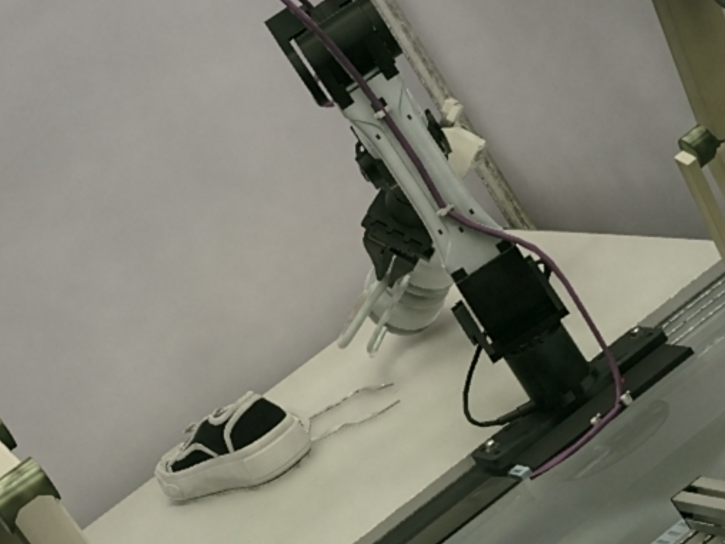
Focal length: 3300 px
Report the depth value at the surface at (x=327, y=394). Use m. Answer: 3.53 m
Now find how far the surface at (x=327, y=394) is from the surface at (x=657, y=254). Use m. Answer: 0.45 m
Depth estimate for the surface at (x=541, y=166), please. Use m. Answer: 3.63 m
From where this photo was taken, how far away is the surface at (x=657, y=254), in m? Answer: 3.25 m
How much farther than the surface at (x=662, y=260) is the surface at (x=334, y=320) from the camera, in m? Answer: 0.50 m
